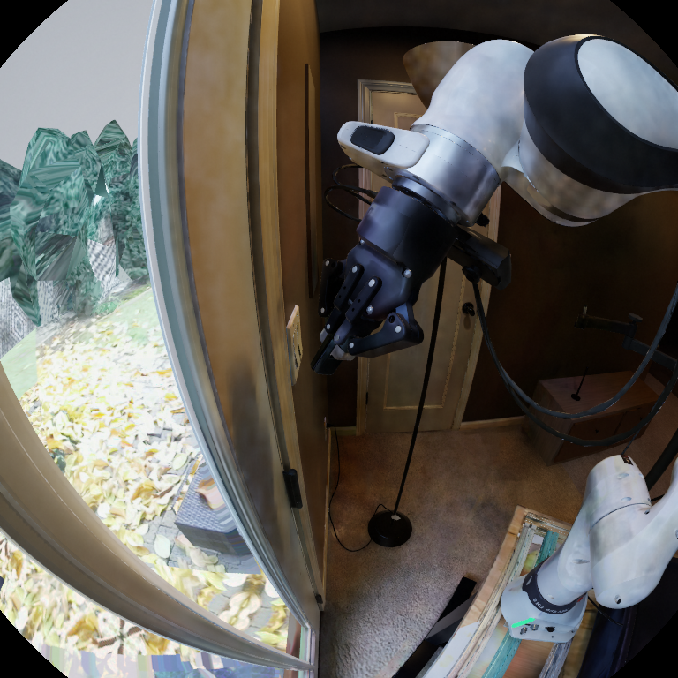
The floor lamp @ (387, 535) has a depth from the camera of 123.2 cm.
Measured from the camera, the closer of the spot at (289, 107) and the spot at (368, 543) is the spot at (289, 107).
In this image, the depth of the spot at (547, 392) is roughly 162.8 cm.
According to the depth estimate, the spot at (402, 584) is 101.4 cm from the camera.
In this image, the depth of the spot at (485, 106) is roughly 15.1 cm.
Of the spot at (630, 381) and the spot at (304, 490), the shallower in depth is the spot at (630, 381).
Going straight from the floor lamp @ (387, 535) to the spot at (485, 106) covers 156.7 cm.
